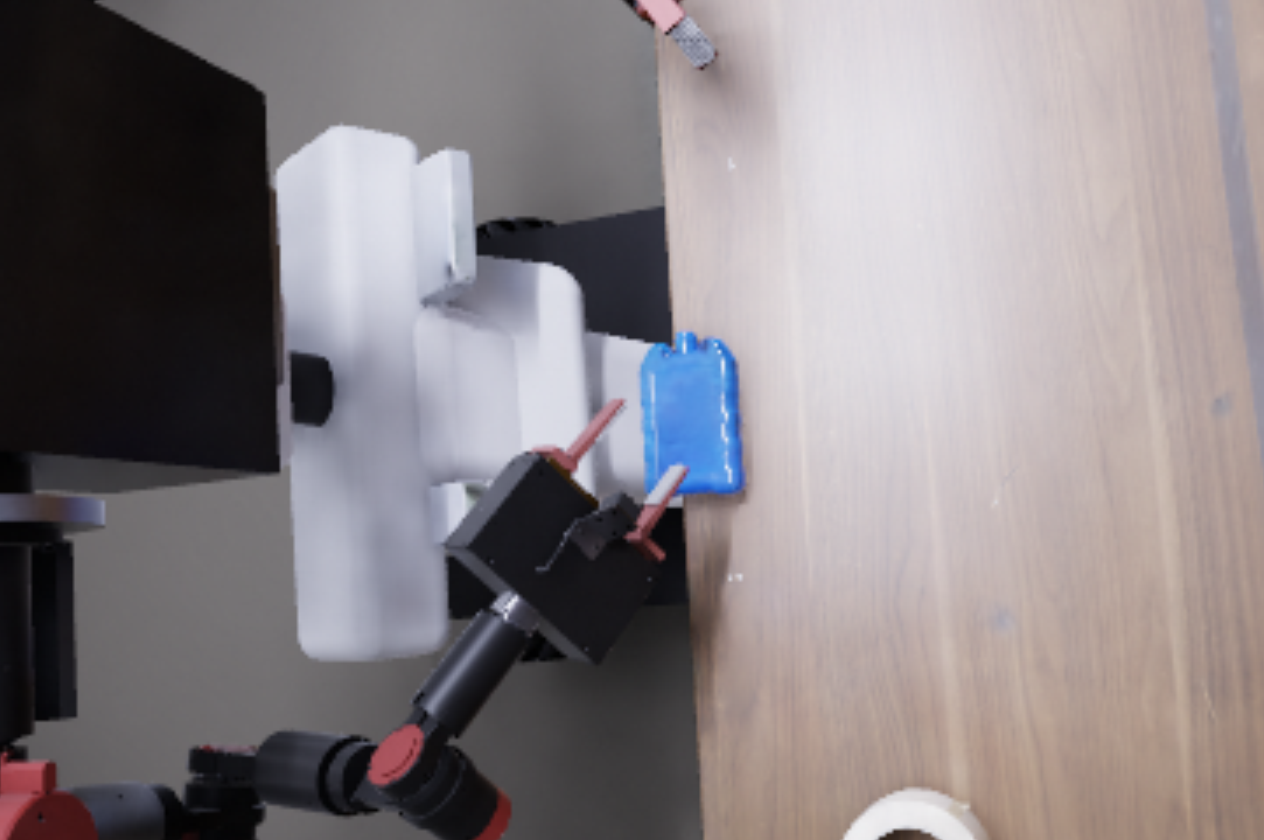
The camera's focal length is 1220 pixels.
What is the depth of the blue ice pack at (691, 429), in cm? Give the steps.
Real span ≈ 13.8 cm
Edge pixels: (686, 332), (695, 492)
Apparent span = √((695 − 686)² + (492 − 332)²) = 160 px
Depth = focal length × real span ÷ apparent span = 1220 × 13.8 ÷ 160 = 105.2 cm
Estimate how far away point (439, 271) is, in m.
1.186
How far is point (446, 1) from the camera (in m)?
2.201
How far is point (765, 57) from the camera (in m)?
1.071
